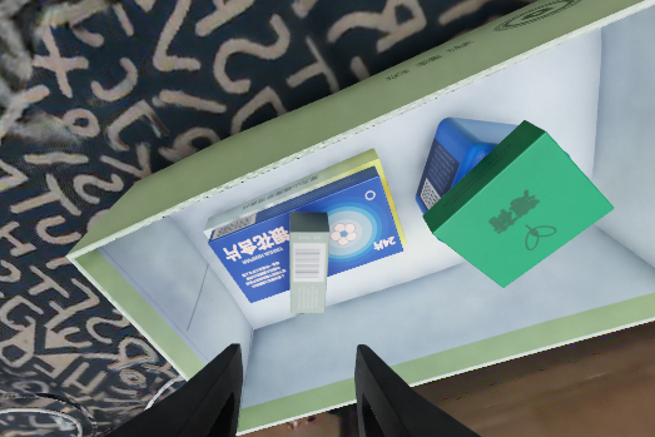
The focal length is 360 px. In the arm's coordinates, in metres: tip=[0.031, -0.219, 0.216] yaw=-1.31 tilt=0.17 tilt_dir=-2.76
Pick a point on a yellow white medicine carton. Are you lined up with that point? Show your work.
Yellow white medicine carton: pixel (333, 170)
Where the gripper would land: (298, 177)
Error right in the picture ≈ 0.021 m
Error up in the picture ≈ 0.009 m
Picture right, in the arm's axes = (cos(yaw), sin(yaw)) = (cos(-1.31), sin(-1.31)) = (0.258, -0.966)
Picture up, in the arm's axes = (-sin(yaw), cos(yaw)) = (0.966, 0.258)
Move = error right × picture right + error up × picture up = 0.021 × (0.258, -0.966) + 0.009 × (0.966, 0.258) = (0.014, -0.018) m
New position = tip + move = (0.031, -0.219) + (0.014, -0.018) = (0.045, -0.237) m
Distance to move = √(0.014² + (-0.018)²) = 0.023 m
Lined up (within 0.02 m)? 0.023 ≥ 0.02, so no
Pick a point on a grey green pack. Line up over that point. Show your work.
Grey green pack: pixel (314, 231)
Where the gripper would land: (298, 177)
Error right in the picture ≈ 0.009 m
Error up in the picture ≈ -0.005 m
Picture right, in the arm's axes = (cos(yaw), sin(yaw)) = (cos(-1.31), sin(-1.31)) = (0.258, -0.966)
Picture up, in the arm's axes = (-sin(yaw), cos(yaw)) = (0.966, 0.258)
Move = error right × picture right + error up × picture up = 0.009 × (0.258, -0.966) + (-0.005) × (0.966, 0.258) = (-0.003, -0.010) m
New position = tip + move = (0.031, -0.219) + (-0.003, -0.010) = (0.028, -0.229) m
Distance to move = √((-0.003)² + (-0.010)²) = 0.010 m
Already lined up (within 0.02 m)? 0.010 < 0.02, so yes
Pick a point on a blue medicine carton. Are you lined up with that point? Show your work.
Blue medicine carton: pixel (242, 244)
Where the gripper would land: (298, 177)
Error right in the picture ≈ -0.034 m
Error up in the picture ≈ -0.028 m
Picture right, in the arm's axes = (cos(yaw), sin(yaw)) = (cos(-1.31), sin(-1.31)) = (0.258, -0.966)
Picture up, in the arm's axes = (-sin(yaw), cos(yaw)) = (0.966, 0.258)
Move = error right × picture right + error up × picture up = -0.034 × (0.258, -0.966) + (-0.028) × (0.966, 0.258) = (-0.036, 0.026) m
New position = tip + move = (0.031, -0.219) + (-0.036, 0.026) = (-0.005, -0.193) m
Distance to move = √((-0.036)² + 0.026²) = 0.044 m
Lined up (within 0.02 m)? 0.044 ≥ 0.02, so no
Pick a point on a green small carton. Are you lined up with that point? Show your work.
Green small carton: pixel (527, 205)
Where the gripper would land: (298, 177)
Error right in the picture ≈ 0.104 m
Error up in the picture ≈ 0.018 m (measured parallel to the ground, though from here the point appears below the landing spot)
Picture right, in the arm's axes = (cos(yaw), sin(yaw)) = (cos(-1.31), sin(-1.31)) = (0.258, -0.966)
Picture up, in the arm's axes = (-sin(yaw), cos(yaw)) = (0.966, 0.258)
Move = error right × picture right + error up × picture up = 0.104 × (0.258, -0.966) + 0.018 × (0.966, 0.258) = (0.044, -0.096) m
New position = tip + move = (0.031, -0.219) + (0.044, -0.096) = (0.075, -0.315) m
Distance to move = √(0.044² + (-0.096)²) = 0.106 m
Lined up (within 0.02 m)? 0.106 ≥ 0.02, so no
